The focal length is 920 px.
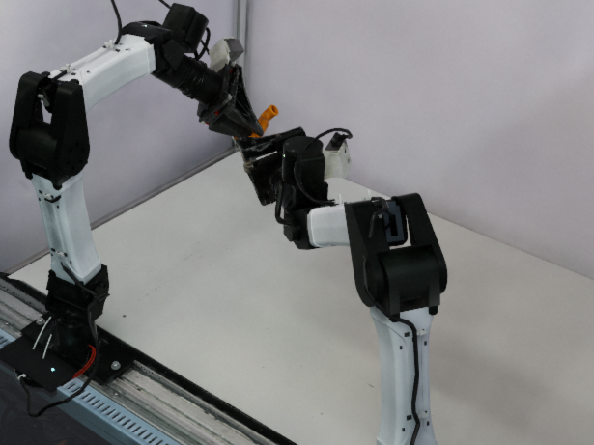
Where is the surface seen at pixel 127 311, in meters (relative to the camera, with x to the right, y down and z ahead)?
(-0.293, 0.153, 1.583)

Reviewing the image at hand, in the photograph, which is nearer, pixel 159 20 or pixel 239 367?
pixel 239 367

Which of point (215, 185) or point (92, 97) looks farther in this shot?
point (215, 185)

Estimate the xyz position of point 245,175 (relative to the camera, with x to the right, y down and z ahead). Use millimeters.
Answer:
(-112, -103, 2012)

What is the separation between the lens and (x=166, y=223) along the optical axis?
5.995ft

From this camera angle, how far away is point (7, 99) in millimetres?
1586

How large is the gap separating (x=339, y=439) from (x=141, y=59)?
63.2cm

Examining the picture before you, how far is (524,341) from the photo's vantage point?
1586 millimetres

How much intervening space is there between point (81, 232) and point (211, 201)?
57.8 centimetres

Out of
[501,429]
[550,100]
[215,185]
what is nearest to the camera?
[501,429]

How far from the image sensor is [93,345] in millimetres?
1457

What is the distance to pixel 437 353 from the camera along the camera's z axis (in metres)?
1.54

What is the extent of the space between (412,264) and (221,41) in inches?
25.63

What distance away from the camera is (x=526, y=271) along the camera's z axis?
1.76 m

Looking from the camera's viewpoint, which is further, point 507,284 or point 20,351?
point 507,284

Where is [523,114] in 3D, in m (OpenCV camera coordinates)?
(0.420, -0.201, 1.732)

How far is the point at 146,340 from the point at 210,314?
127mm

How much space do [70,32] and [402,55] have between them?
25.17 inches

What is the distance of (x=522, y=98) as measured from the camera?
1720 mm

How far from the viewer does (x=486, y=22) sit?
1.70 m

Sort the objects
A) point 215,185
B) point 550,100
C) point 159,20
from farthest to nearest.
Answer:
point 215,185 > point 159,20 > point 550,100

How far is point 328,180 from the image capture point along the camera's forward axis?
2.02 m

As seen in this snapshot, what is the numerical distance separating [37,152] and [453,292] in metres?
0.81
